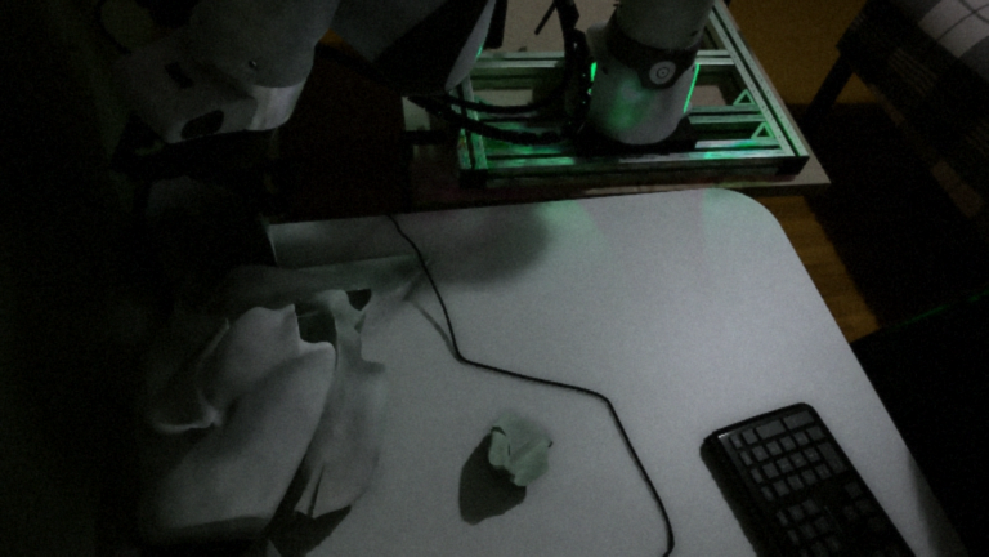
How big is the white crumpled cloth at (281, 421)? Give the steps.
Physical span ≈ 26.5 cm
Edges: (272, 267), (288, 523)
Apparent span = √((288 - 272)² + (523 - 267)²) = 256 px
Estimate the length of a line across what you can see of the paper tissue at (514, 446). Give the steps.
Physical span ≈ 6.9 cm
Edges: (489, 430), (548, 470)
Apparent span = √((548 - 489)² + (470 - 430)²) = 71 px
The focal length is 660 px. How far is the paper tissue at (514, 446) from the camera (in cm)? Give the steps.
Distance = focal length × physical span / apparent span = 660 × 6.9 / 71 = 64.1 cm
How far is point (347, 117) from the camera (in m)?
2.043
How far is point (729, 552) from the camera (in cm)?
64.6
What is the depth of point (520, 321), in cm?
78.0
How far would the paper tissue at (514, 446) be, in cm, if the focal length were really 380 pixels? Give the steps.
Distance = focal length × physical span / apparent span = 380 × 6.9 / 71 = 36.9 cm
